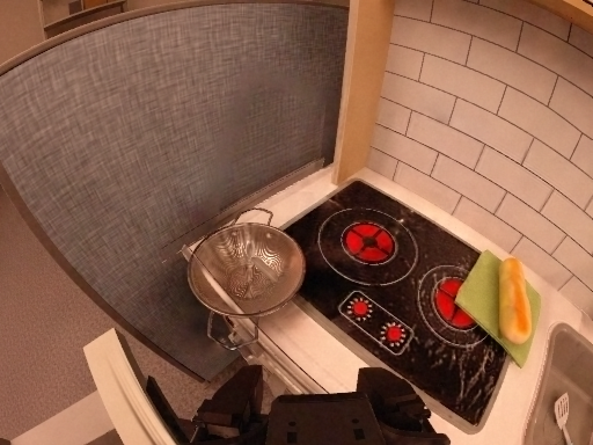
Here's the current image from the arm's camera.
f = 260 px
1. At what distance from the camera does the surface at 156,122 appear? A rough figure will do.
Around 23 cm.
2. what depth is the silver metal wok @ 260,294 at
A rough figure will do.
Around 22 cm.
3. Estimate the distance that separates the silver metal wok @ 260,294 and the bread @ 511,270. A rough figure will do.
Around 26 cm.
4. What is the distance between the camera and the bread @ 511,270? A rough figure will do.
Around 20 cm.
